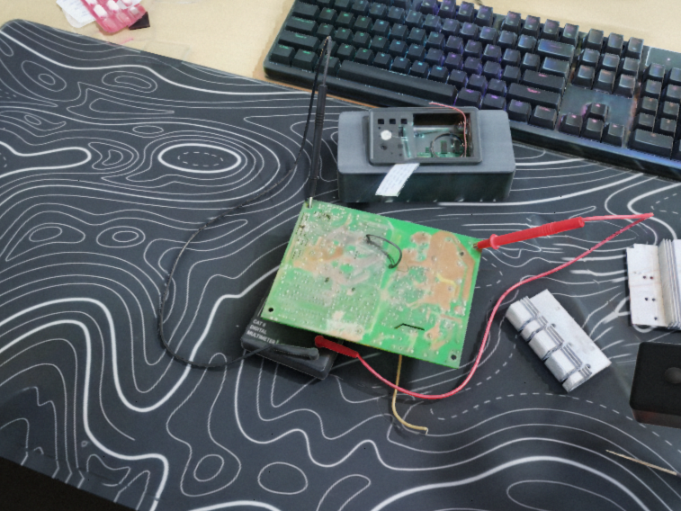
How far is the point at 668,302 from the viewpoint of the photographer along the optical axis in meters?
0.521

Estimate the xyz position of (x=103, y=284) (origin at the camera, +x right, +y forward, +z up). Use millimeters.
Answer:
(-197, 567, -24)

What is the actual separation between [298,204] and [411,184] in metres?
0.103

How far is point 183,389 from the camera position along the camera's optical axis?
0.516m

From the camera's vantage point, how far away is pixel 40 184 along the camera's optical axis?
625 mm

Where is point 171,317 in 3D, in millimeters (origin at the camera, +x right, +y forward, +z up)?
(-136, 549, -49)

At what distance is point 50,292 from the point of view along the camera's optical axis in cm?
56.5

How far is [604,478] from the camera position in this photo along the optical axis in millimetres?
467

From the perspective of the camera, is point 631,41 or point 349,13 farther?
point 349,13

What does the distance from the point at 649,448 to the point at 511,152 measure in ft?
0.839

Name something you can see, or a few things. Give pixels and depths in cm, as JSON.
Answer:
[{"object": "grey enclosure", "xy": [377, 137], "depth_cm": 57.5}, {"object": "black keyboard", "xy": [492, 63], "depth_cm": 64.3}, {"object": "silver finned heatsink plate", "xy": [666, 285], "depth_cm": 53.0}, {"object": "large green circuit board", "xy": [342, 266], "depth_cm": 50.9}]

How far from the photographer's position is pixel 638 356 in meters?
0.369

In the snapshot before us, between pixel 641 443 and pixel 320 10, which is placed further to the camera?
pixel 320 10

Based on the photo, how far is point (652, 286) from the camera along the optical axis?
0.538 metres

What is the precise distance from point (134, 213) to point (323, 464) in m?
0.280

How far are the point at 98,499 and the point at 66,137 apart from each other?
33.8 cm

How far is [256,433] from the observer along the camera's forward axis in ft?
1.627
